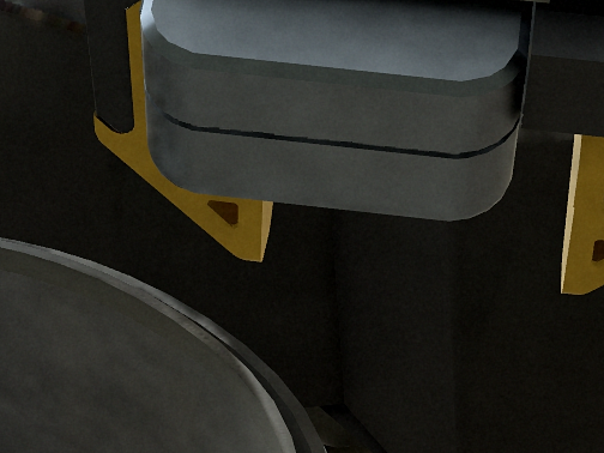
[request] what's the real distance pixel (x=175, y=313) to pixel (x=216, y=103)
Options: 30.1 centimetres | 63.6 centimetres | 284.3 centimetres | 134.5 centimetres
[reply] 30.1 centimetres
[request] What is the direct line distance between pixel (x=455, y=282) and pixel (x=432, y=67)?
Options: 9.3 centimetres | 38.9 centimetres | 19.0 centimetres | 79.7 centimetres
[reply] 38.9 centimetres
[request] Give me the range from the camera to pixel (x=455, y=282).
Options: 12.8 centimetres | 37.4 centimetres | 21.9 centimetres | 63.8 centimetres
[reply] 63.8 centimetres
[request] What's the camera depth reading for pixel (x=163, y=319)?
Options: 15.1 centimetres | 55.5 centimetres | 29.0 centimetres
[reply] 55.5 centimetres
[request] Which one is closer up, pixel (x=432, y=67) or pixel (x=68, y=428)?
Options: pixel (x=68, y=428) | pixel (x=432, y=67)
[reply] pixel (x=432, y=67)
[request] How far is pixel (x=591, y=116) away from pixel (x=68, y=428)?
Options: 77.0 centimetres | 16.3 centimetres | 35.4 centimetres
[reply] 35.4 centimetres
[request] Estimate the camera's range to pixel (x=175, y=313).
Options: 24.1 centimetres | 15.9 centimetres | 36.6 centimetres | 55.5 centimetres
[reply] 55.5 centimetres
